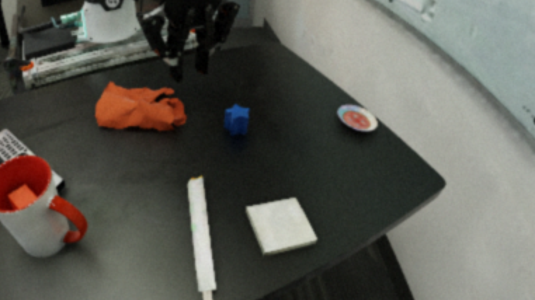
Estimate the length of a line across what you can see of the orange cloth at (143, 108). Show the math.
Actual size ≈ 16.4 cm
Edges: (97, 103), (183, 113)
Size in the image = √((183 - 97)² + (113 - 103)²) = 87 px
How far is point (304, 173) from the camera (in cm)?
54.0
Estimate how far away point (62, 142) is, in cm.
54.7
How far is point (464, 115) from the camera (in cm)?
86.0
